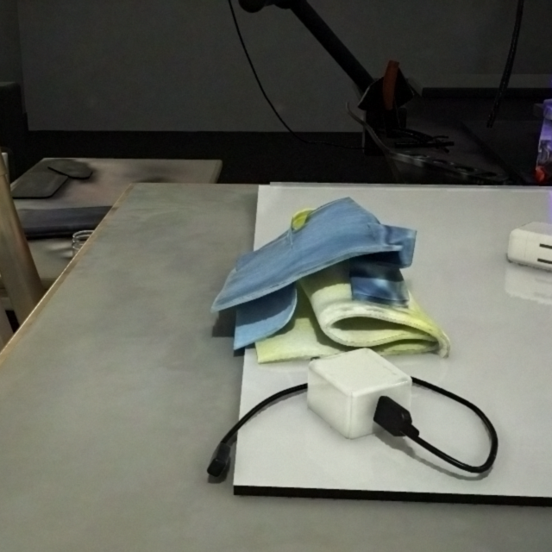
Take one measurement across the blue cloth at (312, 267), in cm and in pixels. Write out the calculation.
Real size ≈ 14.2 cm
Edges: (219, 291), (415, 241)
Size in the image = √((415 − 219)² + (291 − 241)²) = 202 px
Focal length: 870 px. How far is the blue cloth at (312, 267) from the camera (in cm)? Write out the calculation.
Depth = focal length × real size / size in the image = 870 × 14.2 / 202 = 61.2 cm
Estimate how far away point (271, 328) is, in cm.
57.1
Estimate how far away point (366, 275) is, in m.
0.588
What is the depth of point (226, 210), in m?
0.918
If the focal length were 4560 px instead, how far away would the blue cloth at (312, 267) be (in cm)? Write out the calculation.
Depth = focal length × real size / size in the image = 4560 × 14.2 / 202 = 320.6 cm
